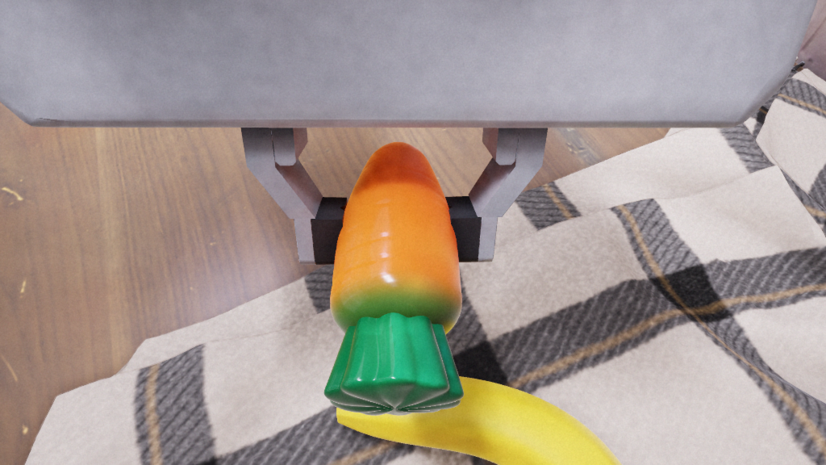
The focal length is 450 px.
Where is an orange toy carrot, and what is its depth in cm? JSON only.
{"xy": [388, 201], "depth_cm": 13.1}
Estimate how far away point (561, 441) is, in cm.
20.5
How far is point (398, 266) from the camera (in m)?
0.118
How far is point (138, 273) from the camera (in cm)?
29.1
